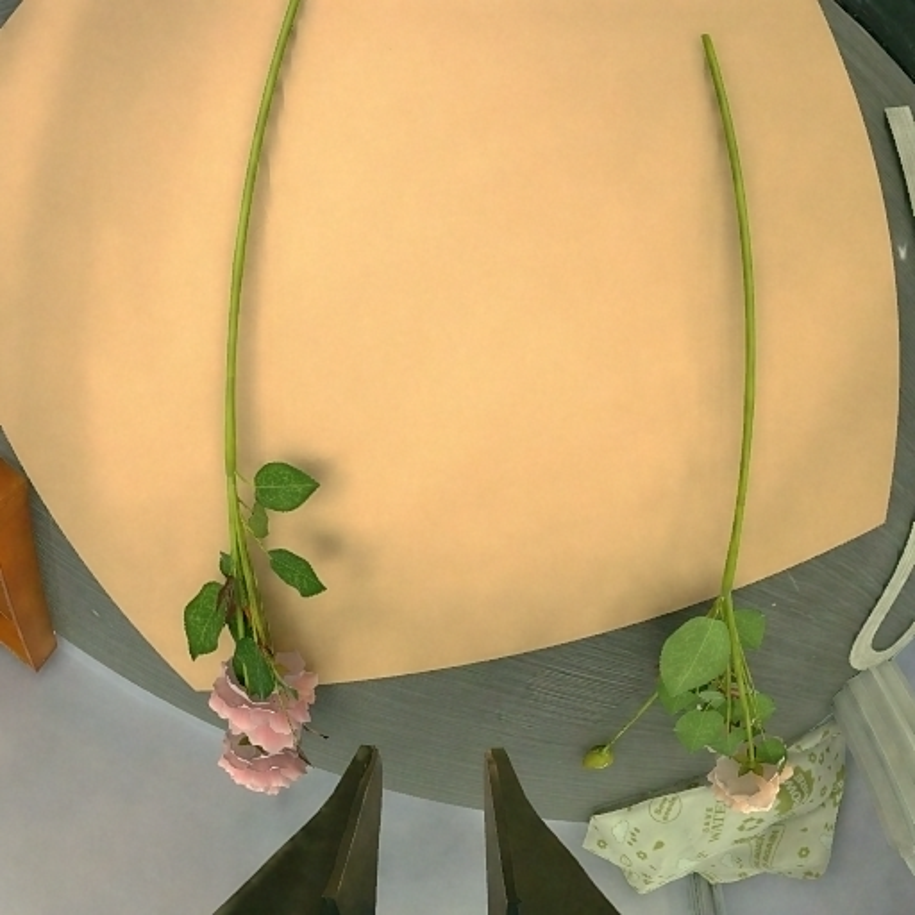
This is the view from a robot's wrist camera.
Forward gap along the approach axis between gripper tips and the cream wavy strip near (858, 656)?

around 5.6 in

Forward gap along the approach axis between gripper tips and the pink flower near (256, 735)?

around 4.5 in

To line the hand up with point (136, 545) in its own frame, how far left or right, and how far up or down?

8.2 in left and 1.2 in up

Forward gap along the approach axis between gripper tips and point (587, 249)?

around 2.2 in

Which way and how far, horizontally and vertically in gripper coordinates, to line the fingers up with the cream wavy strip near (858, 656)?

14.1 in right and 3.3 in down

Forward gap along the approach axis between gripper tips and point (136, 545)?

around 5.4 in

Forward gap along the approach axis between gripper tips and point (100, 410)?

around 3.9 in

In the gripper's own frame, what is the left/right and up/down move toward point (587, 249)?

2.3 in right and 7.0 in up

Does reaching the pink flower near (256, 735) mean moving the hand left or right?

left

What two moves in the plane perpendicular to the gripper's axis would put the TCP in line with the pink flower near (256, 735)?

4.8 in left and 3.3 in down

